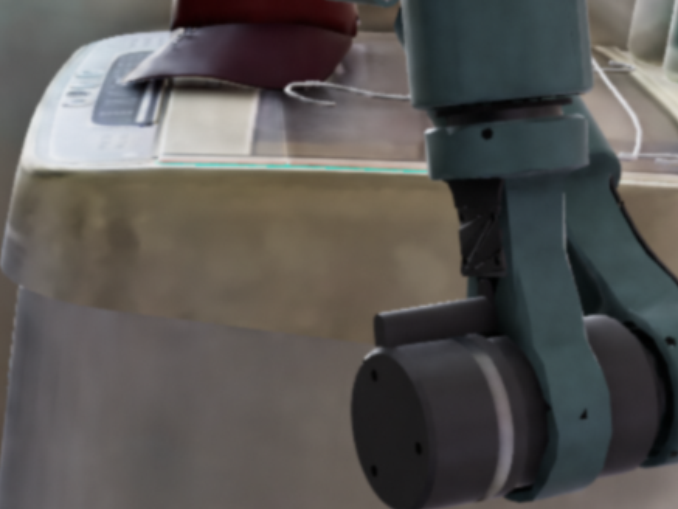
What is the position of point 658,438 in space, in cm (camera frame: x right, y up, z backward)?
(12.3, -7.1, -74.3)

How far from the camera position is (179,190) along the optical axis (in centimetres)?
104.7

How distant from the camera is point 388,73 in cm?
134.2

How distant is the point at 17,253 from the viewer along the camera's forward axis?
1082 mm

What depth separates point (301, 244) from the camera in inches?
41.67

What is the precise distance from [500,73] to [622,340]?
110 mm

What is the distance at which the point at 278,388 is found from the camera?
3.570 feet

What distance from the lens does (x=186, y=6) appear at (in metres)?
1.309

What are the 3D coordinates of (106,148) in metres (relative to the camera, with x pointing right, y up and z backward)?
(-0.134, 0.061, -1.098)

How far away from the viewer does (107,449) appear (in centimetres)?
109.3

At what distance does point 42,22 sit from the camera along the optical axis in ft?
4.992

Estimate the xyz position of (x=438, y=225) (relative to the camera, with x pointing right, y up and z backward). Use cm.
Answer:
(5.5, 1.6, -105.9)

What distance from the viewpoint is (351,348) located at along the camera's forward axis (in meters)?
1.084
